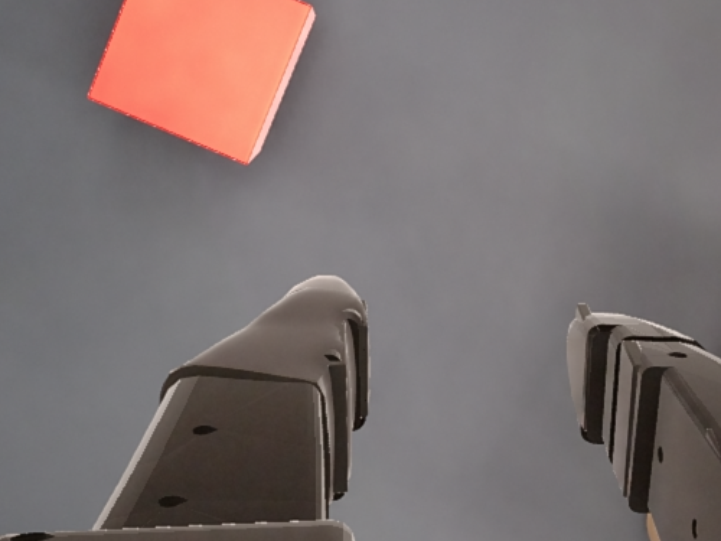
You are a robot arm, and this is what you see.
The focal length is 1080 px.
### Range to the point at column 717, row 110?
21.8 centimetres.

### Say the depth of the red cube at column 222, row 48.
18.5 centimetres.

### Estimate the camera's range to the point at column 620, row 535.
23.4 centimetres.

